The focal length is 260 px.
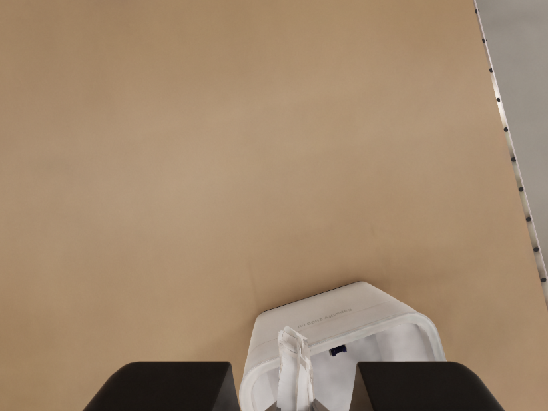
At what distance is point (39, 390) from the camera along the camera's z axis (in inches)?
11.58

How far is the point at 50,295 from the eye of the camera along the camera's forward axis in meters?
0.30

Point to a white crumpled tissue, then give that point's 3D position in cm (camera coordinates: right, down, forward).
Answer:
[293, 390], at (0.9, 8.2, 11.7)

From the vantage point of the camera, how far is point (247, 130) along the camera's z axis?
0.31m

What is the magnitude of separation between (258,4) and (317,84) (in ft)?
0.39

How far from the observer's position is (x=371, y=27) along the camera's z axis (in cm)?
31.6

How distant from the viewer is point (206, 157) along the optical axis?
12.06 inches

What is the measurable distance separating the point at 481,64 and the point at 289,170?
0.29 meters

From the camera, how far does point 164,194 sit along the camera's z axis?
0.997 feet

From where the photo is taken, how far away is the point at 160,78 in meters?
0.31

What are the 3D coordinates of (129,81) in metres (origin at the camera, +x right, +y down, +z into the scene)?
(-0.158, -0.138, 0.309)

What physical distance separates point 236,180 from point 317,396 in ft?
0.84

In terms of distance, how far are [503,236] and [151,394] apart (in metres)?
0.41

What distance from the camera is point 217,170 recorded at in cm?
30.6

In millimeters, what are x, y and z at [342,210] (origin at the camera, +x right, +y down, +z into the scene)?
(82, 5, 306)
